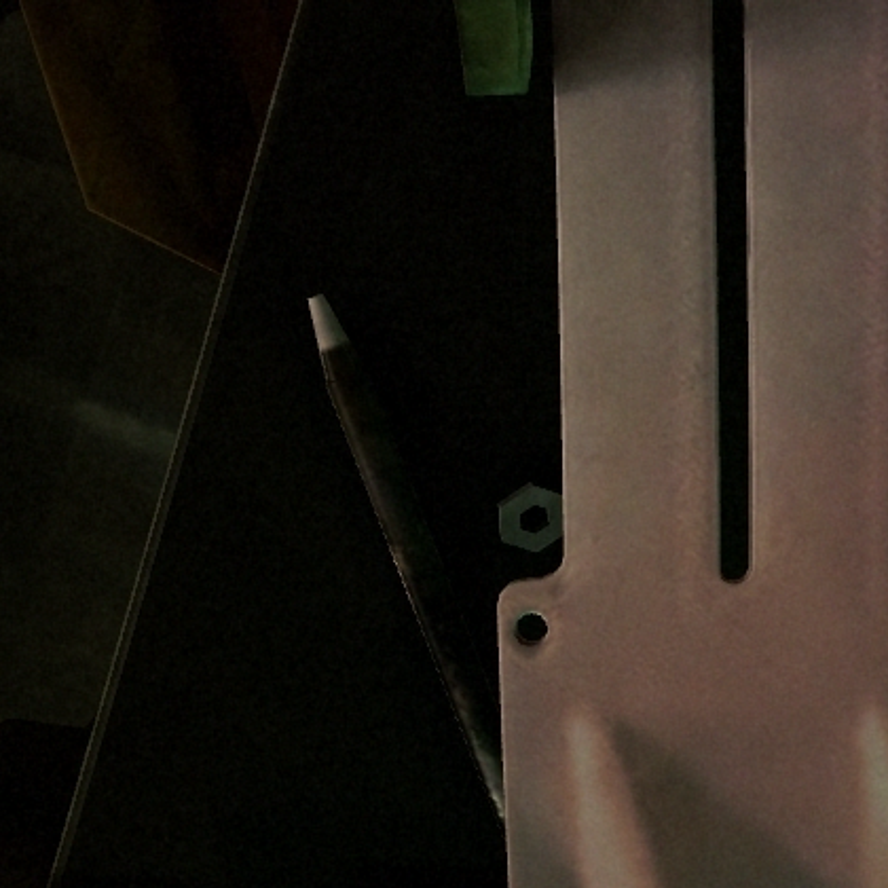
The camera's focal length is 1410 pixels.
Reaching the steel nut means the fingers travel 0.021 m left, 0.053 m down and 0.069 m forward.
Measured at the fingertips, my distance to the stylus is 0.113 m.
